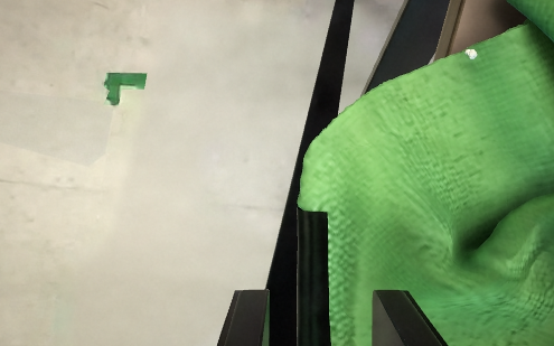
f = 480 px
(1) Let me check the distance from pixel (244, 152) to pixel (504, 17). In cm, please.
Solution: Roughly 72.5 centimeters
(2) Let me know the depth of pixel (536, 158). In cm, please.
Solution: Roughly 14.2 centimeters
(3) Do you think pixel (244, 152) or pixel (441, 94) is closer to the camera?
Solution: Pixel (441, 94)
(4) How far away does pixel (531, 197) sit from the point where this was shot (cm)?
Solution: Roughly 14.7 centimeters
(5) Of the two, pixel (406, 327) and pixel (504, 17), which is closest to the camera?
Solution: Pixel (406, 327)
(6) Depth to pixel (488, 205), please. In cm, please.
Solution: Roughly 14.9 centimeters
